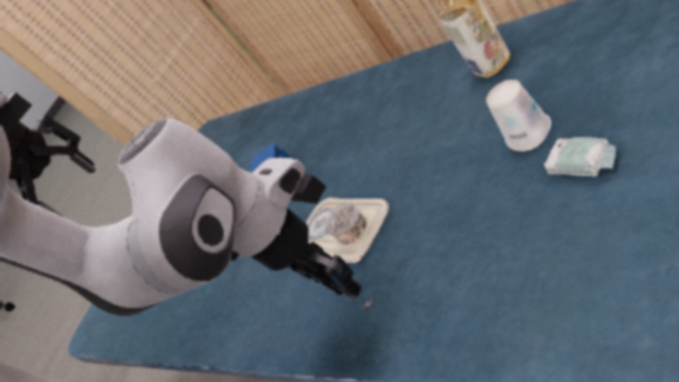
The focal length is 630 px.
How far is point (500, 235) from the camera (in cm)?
85.2
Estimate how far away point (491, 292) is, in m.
0.804
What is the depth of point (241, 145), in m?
1.500
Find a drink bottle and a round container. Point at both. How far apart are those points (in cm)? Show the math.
Drink bottle: pixel (460, 15), depth ≈ 98.9 cm
Round container: pixel (349, 232), depth ≈ 100.2 cm
Offset in the image plane ≈ 37.9 cm
Depth offset = 100.2 - 98.9 = 1.3 cm
Total distance = √(offset in the image plane² + depth offset²) = √(37.9² + 1.3²) = 37.9 cm
